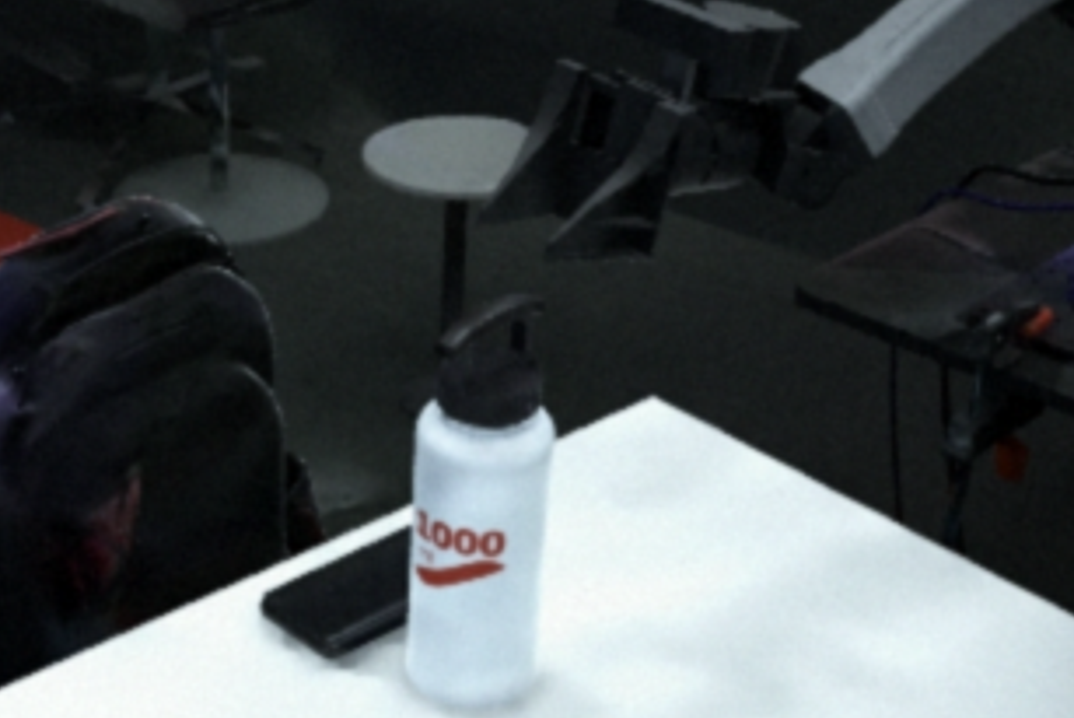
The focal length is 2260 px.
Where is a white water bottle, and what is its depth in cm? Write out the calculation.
Pixel: (502, 506)
Opposite edges: (413, 550), (545, 560)
Apparent size = √((545 − 413)² + (560 − 550)²) = 132 px
Physical size ≈ 8.7 cm
Distance from the camera = focal length × physical size / apparent size = 2260 × 8.7 / 132 = 149.0 cm
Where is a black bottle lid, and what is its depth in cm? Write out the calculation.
Pixel: (481, 397)
Opposite edges: (491, 301), (491, 426)
Apparent size = 426 − 301 = 125 px
Physical size ≈ 7.9 cm
Distance from the camera = focal length × physical size / apparent size = 2260 × 7.9 / 125 = 142.8 cm
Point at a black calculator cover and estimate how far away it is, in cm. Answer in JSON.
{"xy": [337, 604], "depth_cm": 161.5}
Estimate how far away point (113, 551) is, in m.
1.67
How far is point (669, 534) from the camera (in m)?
1.73
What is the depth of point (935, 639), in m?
1.61
